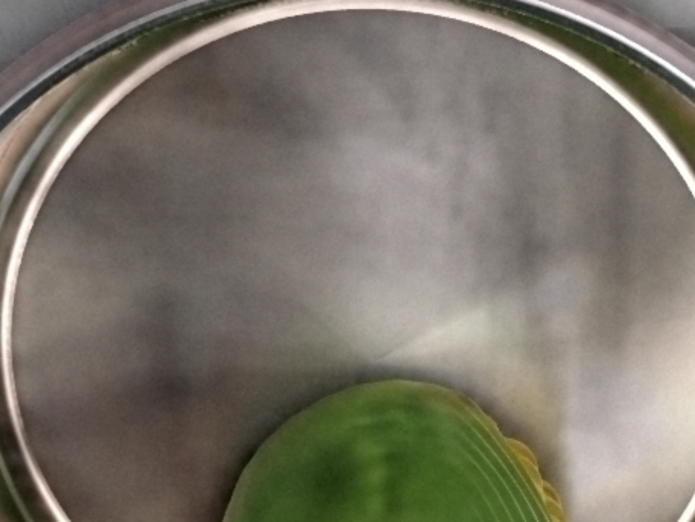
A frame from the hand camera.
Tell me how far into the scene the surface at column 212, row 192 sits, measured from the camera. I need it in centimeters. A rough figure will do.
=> Estimated at 21 cm.
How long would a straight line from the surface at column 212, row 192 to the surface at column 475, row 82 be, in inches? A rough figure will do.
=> They're about 1 in apart.
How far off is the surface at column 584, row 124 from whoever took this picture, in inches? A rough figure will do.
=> Approximately 8 in.
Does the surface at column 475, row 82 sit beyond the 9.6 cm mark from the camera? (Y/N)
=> Y.
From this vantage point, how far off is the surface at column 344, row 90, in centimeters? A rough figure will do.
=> Depth: 21 cm.
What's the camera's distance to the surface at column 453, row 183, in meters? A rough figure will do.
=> 0.21 m or so.
